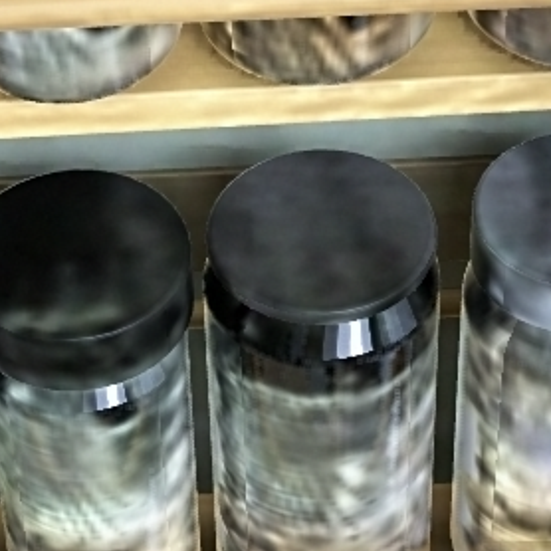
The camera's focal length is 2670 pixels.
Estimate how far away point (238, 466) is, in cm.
54.7
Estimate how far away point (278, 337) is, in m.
0.512
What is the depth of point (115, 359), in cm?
51.0
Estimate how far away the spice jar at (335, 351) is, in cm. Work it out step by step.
Actual size ~ 4.6 cm
Edge pixels: (206, 351), (438, 351)
Apparent size = 438 - 206 = 232 px
Distance = focal length * actual size / apparent size = 2670 * 4.6 / 232 = 52.9 cm
